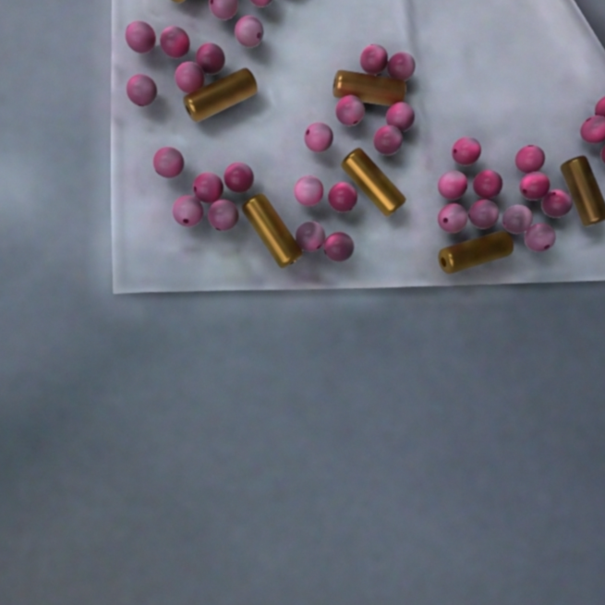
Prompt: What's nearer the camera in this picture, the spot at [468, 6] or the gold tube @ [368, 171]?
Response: The gold tube @ [368, 171].

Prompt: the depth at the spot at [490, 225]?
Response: Approx. 151 millimetres.

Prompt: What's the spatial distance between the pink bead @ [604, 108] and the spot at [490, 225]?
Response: Approx. 53 millimetres.

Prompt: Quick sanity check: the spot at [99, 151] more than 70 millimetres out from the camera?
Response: Yes.

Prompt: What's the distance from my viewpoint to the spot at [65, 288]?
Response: Approx. 137 millimetres.

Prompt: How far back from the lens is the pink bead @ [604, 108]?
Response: Approx. 163 millimetres.

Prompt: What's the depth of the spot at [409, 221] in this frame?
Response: Approx. 154 millimetres.

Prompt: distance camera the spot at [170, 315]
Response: Approx. 140 millimetres.

